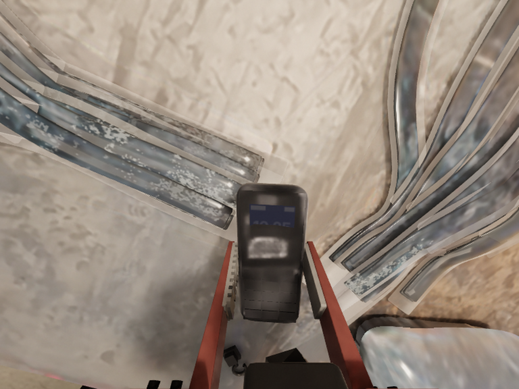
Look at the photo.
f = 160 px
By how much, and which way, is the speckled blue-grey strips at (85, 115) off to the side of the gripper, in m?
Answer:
left: 0.164 metres
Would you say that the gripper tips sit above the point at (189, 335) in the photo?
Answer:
yes
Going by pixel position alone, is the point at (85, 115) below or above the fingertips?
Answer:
above
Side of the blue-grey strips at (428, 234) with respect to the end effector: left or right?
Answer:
right
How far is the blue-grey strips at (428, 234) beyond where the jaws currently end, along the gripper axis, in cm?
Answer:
3.7 centimetres
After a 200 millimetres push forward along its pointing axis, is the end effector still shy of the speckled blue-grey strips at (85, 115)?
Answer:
no
